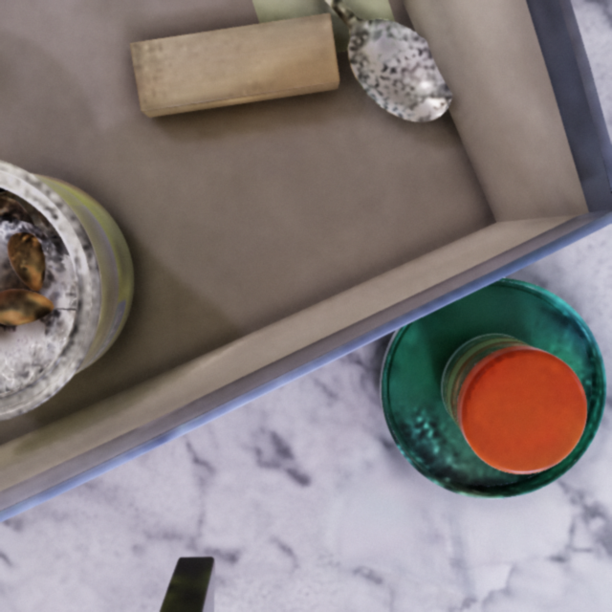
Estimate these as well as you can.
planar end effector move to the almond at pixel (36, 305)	112 mm left, 53 mm up
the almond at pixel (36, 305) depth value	254 mm
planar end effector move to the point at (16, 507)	96 mm left, 7 mm up
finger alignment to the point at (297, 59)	22 mm left, 142 mm up
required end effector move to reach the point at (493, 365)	43 mm right, 33 mm up, 88 mm forward
